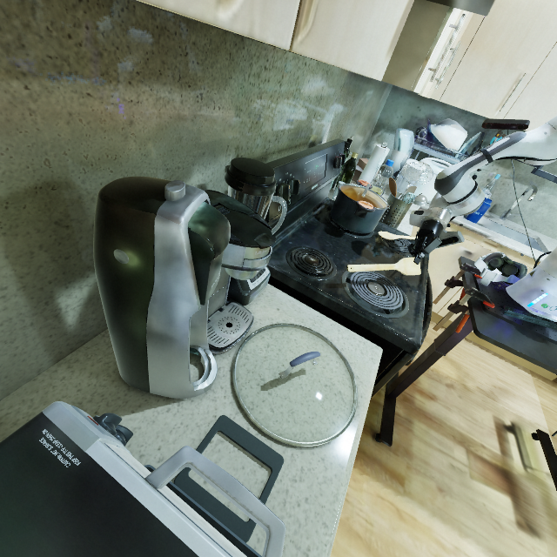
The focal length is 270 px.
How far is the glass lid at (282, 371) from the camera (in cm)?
61.0
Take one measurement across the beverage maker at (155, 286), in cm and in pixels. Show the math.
True size ~ 16.5 cm
Edges: (97, 281), (213, 292)
Size in the image = sqrt((213 - 97)**2 + (292 - 281)**2) = 117 px
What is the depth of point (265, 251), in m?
0.516
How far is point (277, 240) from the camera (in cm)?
101.0
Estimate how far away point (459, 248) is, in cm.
197.1
